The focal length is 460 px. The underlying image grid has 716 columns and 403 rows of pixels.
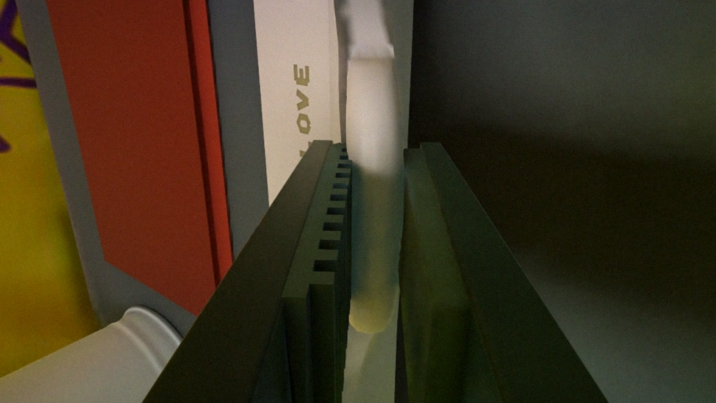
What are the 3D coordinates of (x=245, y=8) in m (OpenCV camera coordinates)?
(-0.038, -0.065, 0.157)

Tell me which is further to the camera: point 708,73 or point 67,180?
point 67,180

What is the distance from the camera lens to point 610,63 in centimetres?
10.0

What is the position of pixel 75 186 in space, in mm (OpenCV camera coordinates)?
(-175, -9, 285)

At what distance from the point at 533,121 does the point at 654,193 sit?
0.100ft

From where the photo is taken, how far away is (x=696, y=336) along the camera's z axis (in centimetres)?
10.6

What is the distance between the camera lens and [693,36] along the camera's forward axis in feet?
0.29

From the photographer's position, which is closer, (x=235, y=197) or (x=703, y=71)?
(x=703, y=71)

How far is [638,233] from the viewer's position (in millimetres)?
107

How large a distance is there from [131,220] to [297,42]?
0.16 m

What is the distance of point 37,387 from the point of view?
219 millimetres

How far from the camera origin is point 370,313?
0.254 ft

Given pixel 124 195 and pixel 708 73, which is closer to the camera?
pixel 708 73

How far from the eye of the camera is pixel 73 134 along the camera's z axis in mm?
264

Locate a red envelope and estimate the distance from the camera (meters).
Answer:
(110, 94), 0.218 meters

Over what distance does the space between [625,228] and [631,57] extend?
0.04 meters

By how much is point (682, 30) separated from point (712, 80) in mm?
11

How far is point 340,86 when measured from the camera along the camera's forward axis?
0.07 meters
